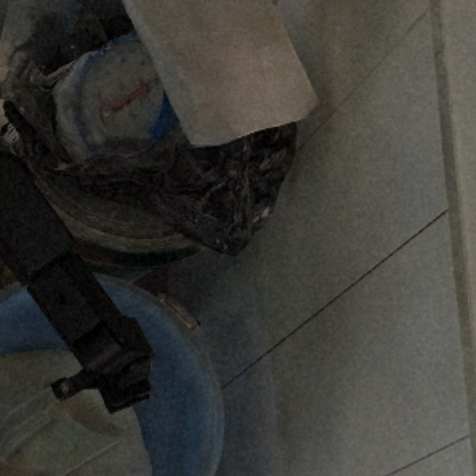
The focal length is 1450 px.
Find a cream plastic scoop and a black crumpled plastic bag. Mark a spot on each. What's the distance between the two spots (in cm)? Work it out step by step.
Cream plastic scoop: pixel (40, 423), depth ≈ 247.3 cm
Black crumpled plastic bag: pixel (45, 109), depth ≈ 241.3 cm
Gap in the image plane ≈ 52.6 cm
Depth gap = 247.3 − 241.3 = 6.0 cm
Total distance = √(gap in the image plane² + depth gap²) = √(52.6² + 6.0²) = 52.9 cm
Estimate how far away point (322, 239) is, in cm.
225.8
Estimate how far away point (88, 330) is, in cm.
200.2
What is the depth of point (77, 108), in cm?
240.4
